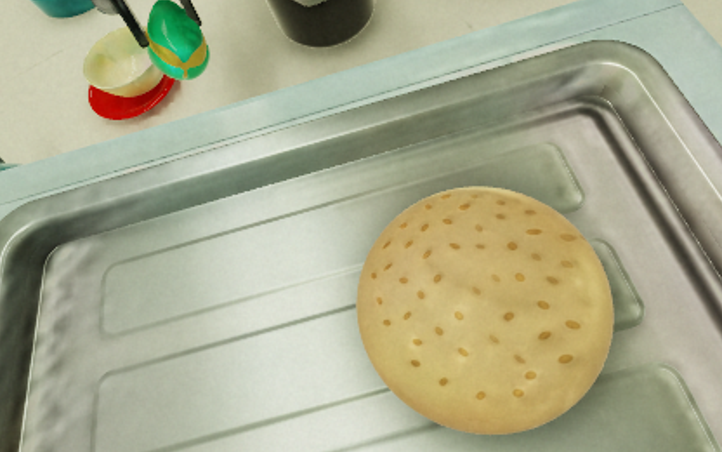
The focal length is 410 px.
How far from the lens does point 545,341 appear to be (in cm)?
9.0

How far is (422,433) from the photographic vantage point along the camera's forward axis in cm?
10.8

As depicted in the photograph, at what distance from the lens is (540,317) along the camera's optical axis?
9.1 cm

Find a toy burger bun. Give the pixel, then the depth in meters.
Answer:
(493, 280), 0.096 meters

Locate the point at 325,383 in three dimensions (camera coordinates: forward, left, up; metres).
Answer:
(0.117, 0.009, -0.042)

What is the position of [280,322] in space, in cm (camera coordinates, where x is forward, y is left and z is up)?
(12.6, 2.3, -2.8)

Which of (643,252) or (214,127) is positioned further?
(214,127)

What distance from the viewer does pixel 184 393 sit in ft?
0.40

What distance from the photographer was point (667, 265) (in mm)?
112

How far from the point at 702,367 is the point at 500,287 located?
58mm

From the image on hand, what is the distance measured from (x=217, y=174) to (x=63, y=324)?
68 mm

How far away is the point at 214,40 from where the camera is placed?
1.498 ft

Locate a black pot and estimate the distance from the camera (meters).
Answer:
[316,13], 0.374 meters

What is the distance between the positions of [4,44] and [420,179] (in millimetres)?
628

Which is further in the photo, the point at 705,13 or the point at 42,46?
the point at 42,46

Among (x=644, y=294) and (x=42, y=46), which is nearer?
(x=644, y=294)

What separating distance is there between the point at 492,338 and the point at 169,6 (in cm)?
32.6

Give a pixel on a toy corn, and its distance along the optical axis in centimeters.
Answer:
[184, 47], 28.8 centimeters

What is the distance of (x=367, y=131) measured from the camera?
13.5cm

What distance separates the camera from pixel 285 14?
38.6 centimetres
